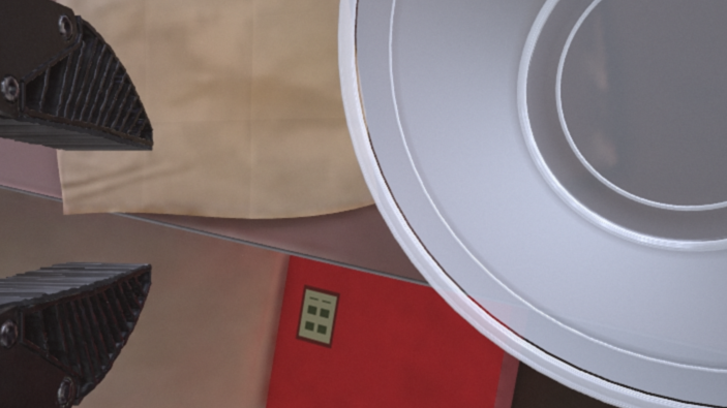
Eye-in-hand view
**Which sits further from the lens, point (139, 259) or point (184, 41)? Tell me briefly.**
Of the pair point (184, 41) and point (139, 259), the one farther out is point (139, 259).

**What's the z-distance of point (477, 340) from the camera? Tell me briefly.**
From the lens, point (477, 340) is about 0.768 m away.

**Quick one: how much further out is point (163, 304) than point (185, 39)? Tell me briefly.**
The front-to-back separation from point (185, 39) back to point (163, 304) is 0.389 m.

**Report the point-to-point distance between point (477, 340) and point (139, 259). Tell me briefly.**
Taking depth into account, point (477, 340) and point (139, 259) are 0.382 m apart.

